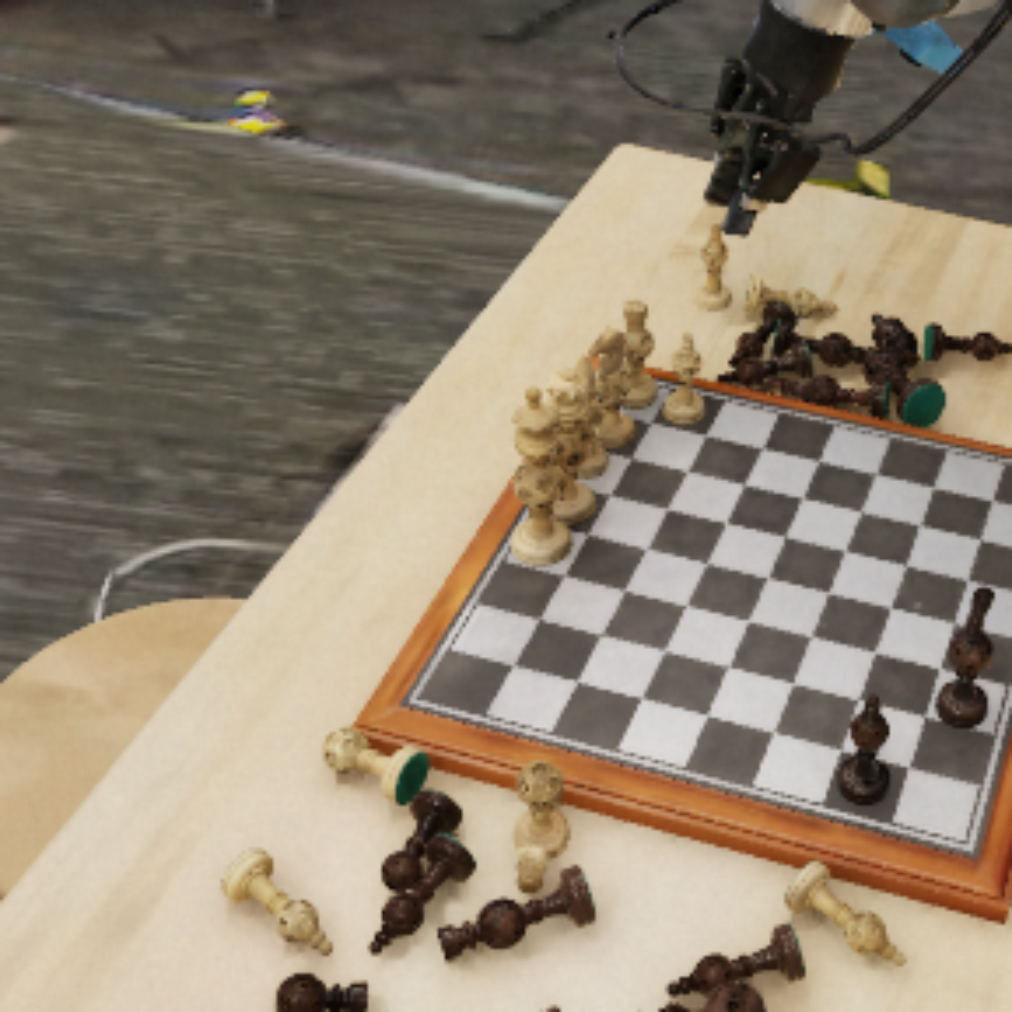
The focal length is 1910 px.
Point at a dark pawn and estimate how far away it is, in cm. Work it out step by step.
Position in the image: (779, 957)
Edge pixels: (694, 994), (801, 946)
Span in the image = √((801 − 694)² + (994 − 946)²) = 117 px
Physical span ≈ 5.8 cm
Depth = focal length × physical span ÷ span in the image = 1910 × 5.8 ÷ 117 = 94.7 cm
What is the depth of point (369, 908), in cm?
99.3
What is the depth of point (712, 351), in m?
1.401
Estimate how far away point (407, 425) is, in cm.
131.4
